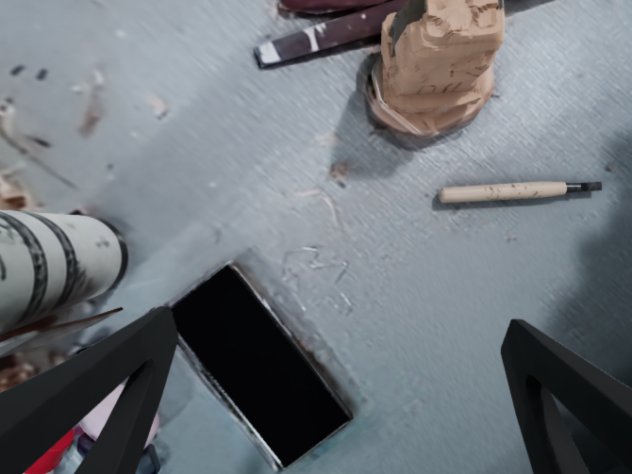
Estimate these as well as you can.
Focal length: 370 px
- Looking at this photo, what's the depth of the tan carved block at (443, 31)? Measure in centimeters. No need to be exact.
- That's 20 cm.
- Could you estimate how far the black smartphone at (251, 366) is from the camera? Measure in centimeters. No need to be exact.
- Estimated at 31 cm.
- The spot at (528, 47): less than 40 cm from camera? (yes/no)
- Yes.
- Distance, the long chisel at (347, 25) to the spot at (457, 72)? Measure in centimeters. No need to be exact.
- I get 11 cm.
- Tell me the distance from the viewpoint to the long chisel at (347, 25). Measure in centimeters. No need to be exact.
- The depth is 29 cm.
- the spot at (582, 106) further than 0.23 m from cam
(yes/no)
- Yes.
